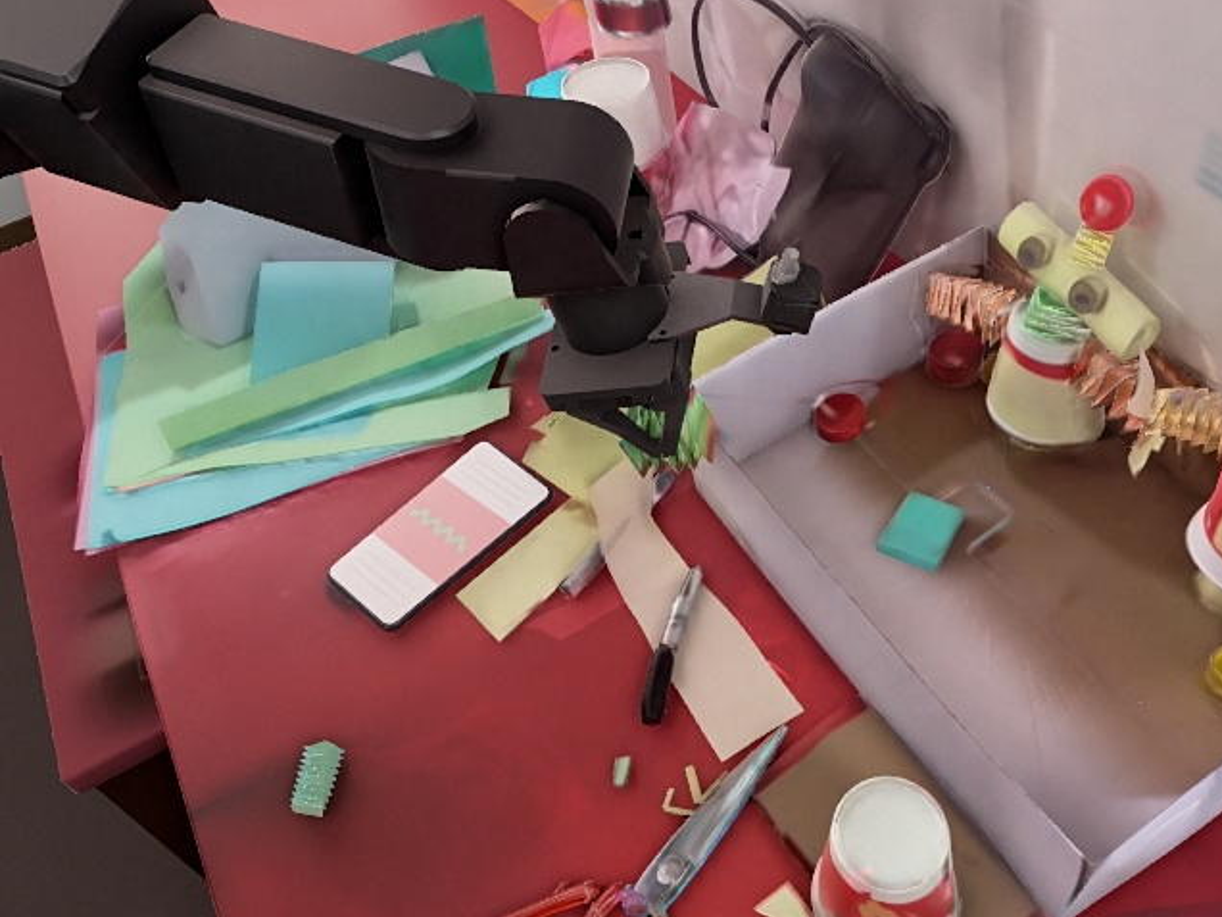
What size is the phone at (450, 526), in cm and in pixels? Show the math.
Actual size ≈ 14.5 cm
Edge pixels: (355, 606), (522, 466)
Size in the image = sqrt((522 - 355)^2 + (606 - 466)^2) = 218 px
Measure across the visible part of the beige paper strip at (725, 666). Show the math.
Actual size ≈ 5.5 cm
Edge pixels: (682, 699), (755, 645)
Size in the image = sqrt((755 - 682)^2 + (699 - 645)^2) = 91 px
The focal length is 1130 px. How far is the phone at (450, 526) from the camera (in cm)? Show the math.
Depth = focal length * actual size / size in the image = 1130 * 14.5 / 218 = 75.2 cm
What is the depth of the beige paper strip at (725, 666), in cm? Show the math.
Depth = focal length * actual size / size in the image = 1130 * 5.5 / 91 = 68.3 cm
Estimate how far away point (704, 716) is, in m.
0.655
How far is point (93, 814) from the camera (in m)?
1.478
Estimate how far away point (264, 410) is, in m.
0.849
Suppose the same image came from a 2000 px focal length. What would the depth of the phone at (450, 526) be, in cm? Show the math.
Depth = focal length * actual size / size in the image = 2000 * 14.5 / 218 = 133.0 cm
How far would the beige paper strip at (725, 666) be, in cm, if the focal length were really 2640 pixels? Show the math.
Depth = focal length * actual size / size in the image = 2640 * 5.5 / 91 = 159.6 cm
